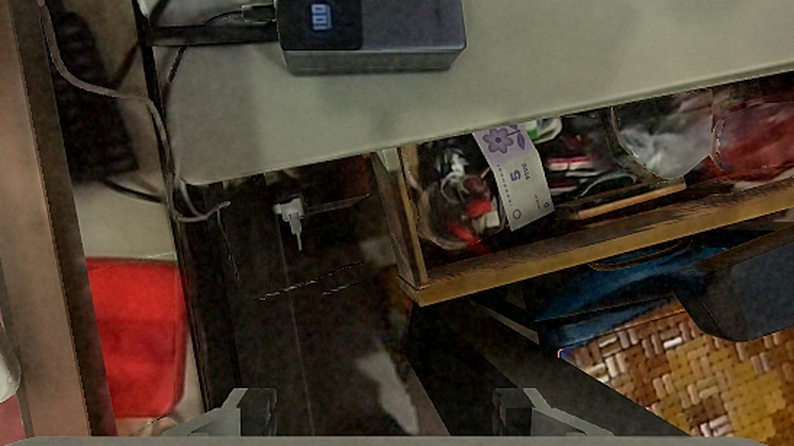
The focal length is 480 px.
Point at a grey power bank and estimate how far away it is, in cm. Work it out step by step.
Position in the image: (310, 20)
Opposite edges: (148, 28), (463, 20)
Span in pixels = √((463 - 148)² + (28 - 20)²) = 315 px
True span ≈ 22.0 cm
Depth = focal length · true span / span in pixels = 480 · 22.0 / 315 = 33.5 cm
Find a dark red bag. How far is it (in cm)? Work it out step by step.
Position in the image: (761, 129)
Opposite edges: (763, 104), (771, 166)
Span in pixels = √((771 - 763)² + (166 - 104)²) = 63 px
True span ≈ 6.8 cm
Depth = focal length · true span / span in pixels = 480 · 6.8 / 63 = 51.8 cm
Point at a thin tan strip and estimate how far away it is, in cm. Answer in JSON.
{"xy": [612, 200], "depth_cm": 49.7}
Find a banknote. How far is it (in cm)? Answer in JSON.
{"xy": [512, 148], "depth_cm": 52.4}
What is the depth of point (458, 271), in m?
0.485
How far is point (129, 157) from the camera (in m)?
0.390
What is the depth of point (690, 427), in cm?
72.1
